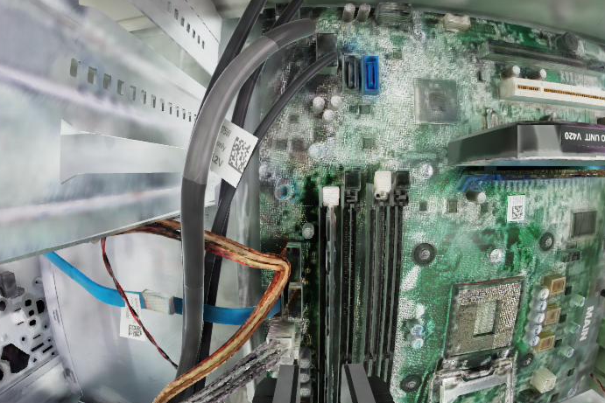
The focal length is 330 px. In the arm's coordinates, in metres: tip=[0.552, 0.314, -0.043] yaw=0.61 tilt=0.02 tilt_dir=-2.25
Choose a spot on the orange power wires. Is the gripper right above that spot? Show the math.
Orange power wires: at (220, 248)
Where the gripper would land: (320, 332)
Offset right in the image ≈ -0.035 m
Offset up in the image ≈ 0.050 m
Image right, in the arm's axes = (cos(yaw), sin(yaw)) = (cos(0.61), sin(0.61)) = (0.820, 0.573)
Image up, in the arm's axes = (-sin(yaw), cos(yaw)) = (-0.573, 0.820)
Move = offset right × image right + offset up × image up = -0.035 × (0.820, 0.573) + 0.050 × (-0.573, 0.820) = (-0.057, 0.021) m
Goal = tip + move = (0.552, 0.314) + (-0.057, 0.021) = (0.495, 0.335) m
Distance to move = √((-0.057)² + 0.021²) = 0.061 m
Lined up (within 0.02 m)? 0.061 ≥ 0.02, so no
